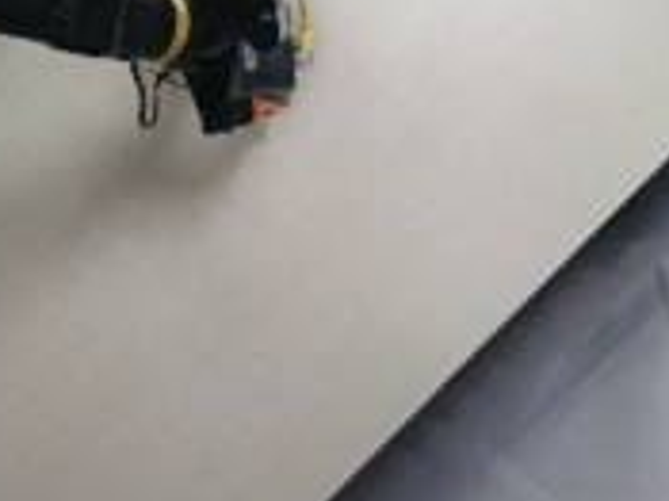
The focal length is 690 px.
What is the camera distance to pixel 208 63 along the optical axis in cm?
57.0

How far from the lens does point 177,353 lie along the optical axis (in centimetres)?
69.7

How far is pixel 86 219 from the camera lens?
68.2 cm

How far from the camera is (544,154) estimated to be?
732 millimetres

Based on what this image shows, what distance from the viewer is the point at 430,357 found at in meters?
0.72

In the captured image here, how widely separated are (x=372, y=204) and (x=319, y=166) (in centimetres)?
6.4

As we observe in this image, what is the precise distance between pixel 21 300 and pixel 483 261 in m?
0.47

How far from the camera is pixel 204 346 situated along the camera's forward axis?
27.56 inches

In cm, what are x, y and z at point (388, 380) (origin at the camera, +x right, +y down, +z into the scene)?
(4.2, 12.6, 72.2)

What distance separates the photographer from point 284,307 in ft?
2.32

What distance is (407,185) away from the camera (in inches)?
28.28

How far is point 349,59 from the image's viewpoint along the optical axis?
0.71 metres

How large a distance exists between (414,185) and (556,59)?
17.1 centimetres

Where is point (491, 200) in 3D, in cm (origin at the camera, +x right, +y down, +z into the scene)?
(13.6, -4.9, 72.7)

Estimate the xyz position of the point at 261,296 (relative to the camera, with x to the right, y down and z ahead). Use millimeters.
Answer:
(-78, 46, 705)
